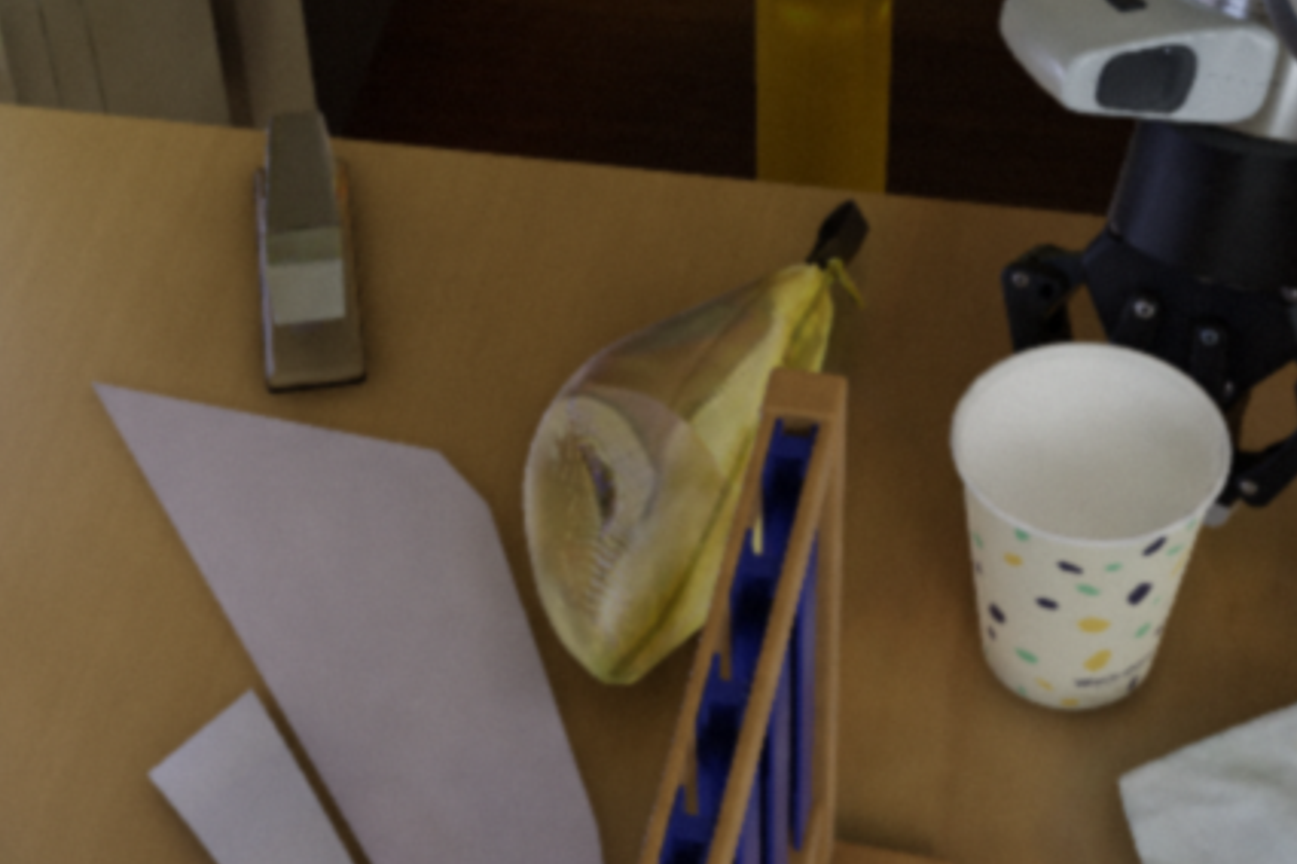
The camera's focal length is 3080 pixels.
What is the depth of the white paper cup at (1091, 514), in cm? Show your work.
Real size ≈ 13.0 cm
Edges: (1091, 341), (1091, 707)
Size in the image = 707 - 341 = 366 px
Distance from the camera = focal length · real size / size in the image = 3080 · 13.0 / 366 = 109.4 cm
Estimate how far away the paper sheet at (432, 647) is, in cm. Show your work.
Real size ≈ 10.0 cm
Edges: (293, 729), (518, 597)
Size in the image = √((518 - 293)² + (729 - 597)²) = 261 px
Distance from the camera = focal length · real size / size in the image = 3080 · 10.0 / 261 = 118.0 cm
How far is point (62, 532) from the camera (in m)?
1.205
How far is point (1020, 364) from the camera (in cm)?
105.6
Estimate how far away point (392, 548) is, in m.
1.177
